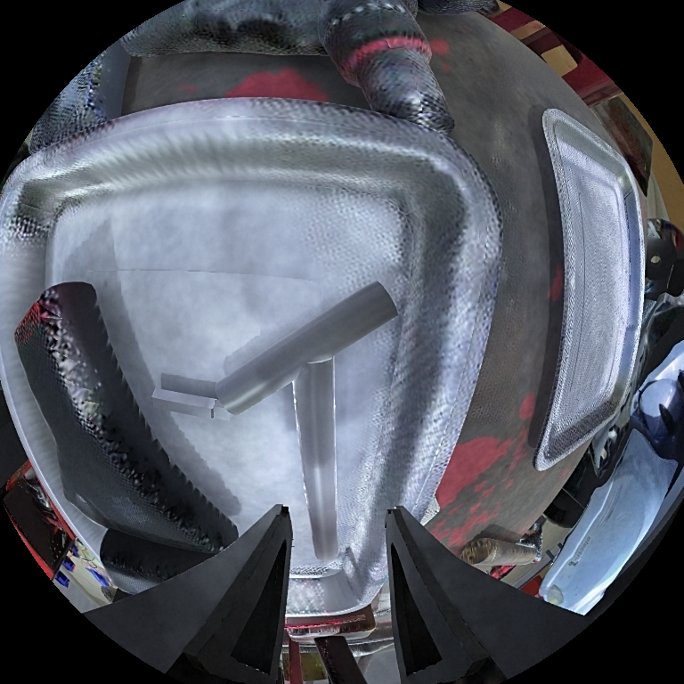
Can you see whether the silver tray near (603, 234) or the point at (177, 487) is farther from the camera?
I'd go with the silver tray near (603, 234).
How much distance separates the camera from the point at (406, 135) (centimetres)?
The point at (406, 135) sits about 6.2 centimetres away.
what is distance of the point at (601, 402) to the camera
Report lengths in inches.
Somewhere near 7.2 inches.
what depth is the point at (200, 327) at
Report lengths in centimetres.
It's 10.4 centimetres away.
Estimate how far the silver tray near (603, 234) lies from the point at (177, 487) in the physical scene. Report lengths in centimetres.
It's about 35.9 centimetres.
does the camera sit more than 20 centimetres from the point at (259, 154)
no
